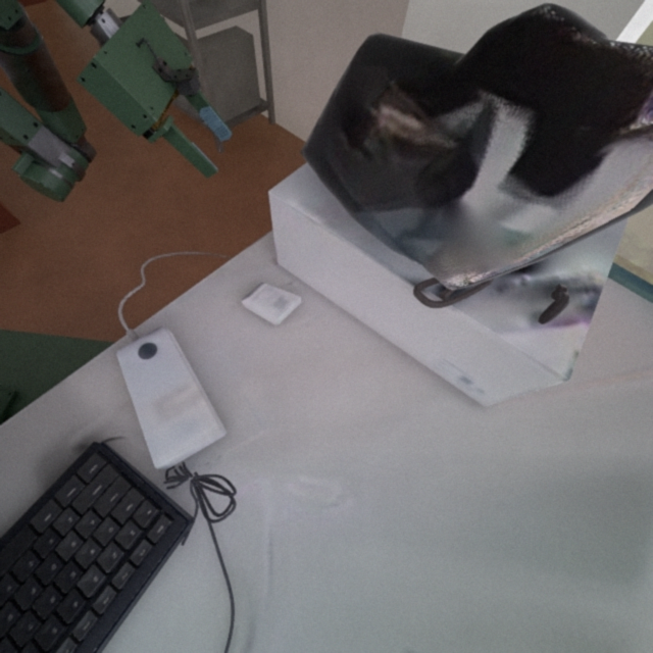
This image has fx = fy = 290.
Measured point to point, the white power bank at (163, 407) and the spot at (478, 291) are 13.5 in apart.
Measured point to point, the crumpled bag at (553, 180) and the white charger plug at (269, 303) are 12.0 in apart.
Measured point to point, the spot at (591, 249) and the dark grey cable at (234, 504) are 17.7 in apart.
